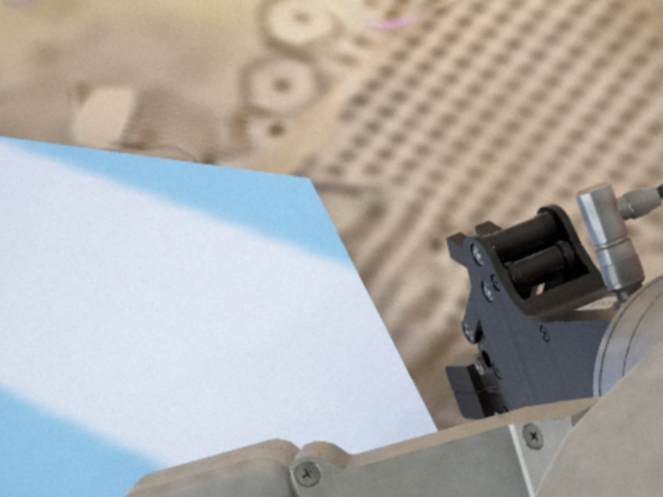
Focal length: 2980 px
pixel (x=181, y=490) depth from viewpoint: 652mm
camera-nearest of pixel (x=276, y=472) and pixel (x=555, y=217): pixel (x=276, y=472)
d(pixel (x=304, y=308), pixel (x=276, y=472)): 175mm
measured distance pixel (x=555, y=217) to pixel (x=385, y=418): 77mm
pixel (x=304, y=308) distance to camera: 820mm
